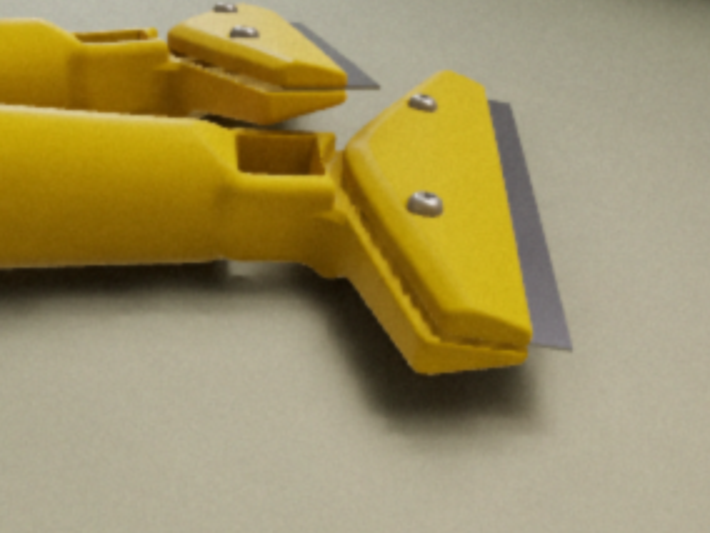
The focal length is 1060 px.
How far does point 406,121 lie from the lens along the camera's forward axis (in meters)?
0.205

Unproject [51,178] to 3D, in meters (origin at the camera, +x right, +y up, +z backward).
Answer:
(-0.047, 0.014, -0.173)

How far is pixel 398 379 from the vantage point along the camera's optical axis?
164 mm

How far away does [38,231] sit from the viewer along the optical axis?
0.576ft

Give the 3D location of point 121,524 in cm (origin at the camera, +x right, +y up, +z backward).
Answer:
(-2.8, -3.1, -13.9)

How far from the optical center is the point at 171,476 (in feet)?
0.481

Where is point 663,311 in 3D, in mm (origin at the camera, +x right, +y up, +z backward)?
(54, -8, -180)

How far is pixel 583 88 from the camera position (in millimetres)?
272

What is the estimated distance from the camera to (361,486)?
14.4 cm

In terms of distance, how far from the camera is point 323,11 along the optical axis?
0.324 m

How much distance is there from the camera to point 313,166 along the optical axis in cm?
19.4

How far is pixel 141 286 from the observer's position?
0.187 metres
